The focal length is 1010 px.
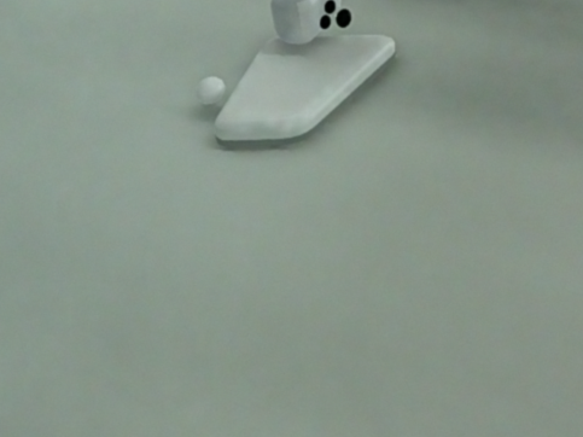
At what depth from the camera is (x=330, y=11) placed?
66.6cm

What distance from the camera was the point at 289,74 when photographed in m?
0.646

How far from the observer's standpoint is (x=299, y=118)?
0.608 metres

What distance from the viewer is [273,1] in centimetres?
65.6
